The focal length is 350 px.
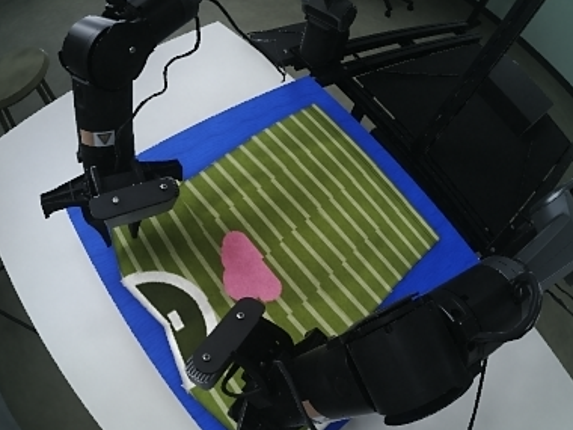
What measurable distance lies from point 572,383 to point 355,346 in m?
0.76

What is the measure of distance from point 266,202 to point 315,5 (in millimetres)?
386

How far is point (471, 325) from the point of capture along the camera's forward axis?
0.527 feet

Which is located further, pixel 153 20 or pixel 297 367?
pixel 153 20

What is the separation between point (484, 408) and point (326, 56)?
752mm

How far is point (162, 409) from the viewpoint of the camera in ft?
1.35

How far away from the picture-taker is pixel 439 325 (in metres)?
0.17

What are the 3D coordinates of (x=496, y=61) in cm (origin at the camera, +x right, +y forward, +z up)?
(34.2, 46.4, 25.7)

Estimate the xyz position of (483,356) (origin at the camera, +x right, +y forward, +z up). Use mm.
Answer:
(115, 169, -81)

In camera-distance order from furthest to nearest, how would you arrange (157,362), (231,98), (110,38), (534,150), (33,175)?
1. (534,150)
2. (231,98)
3. (33,175)
4. (157,362)
5. (110,38)

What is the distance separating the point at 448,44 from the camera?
0.94 meters

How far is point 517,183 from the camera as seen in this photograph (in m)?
0.75

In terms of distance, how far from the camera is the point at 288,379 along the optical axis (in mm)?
213

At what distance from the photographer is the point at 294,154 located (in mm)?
535

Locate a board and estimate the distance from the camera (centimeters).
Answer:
(235, 124), 54.8 centimeters

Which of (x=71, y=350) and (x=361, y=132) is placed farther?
(x=361, y=132)

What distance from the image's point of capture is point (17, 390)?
0.91 m

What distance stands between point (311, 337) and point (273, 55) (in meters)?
0.63
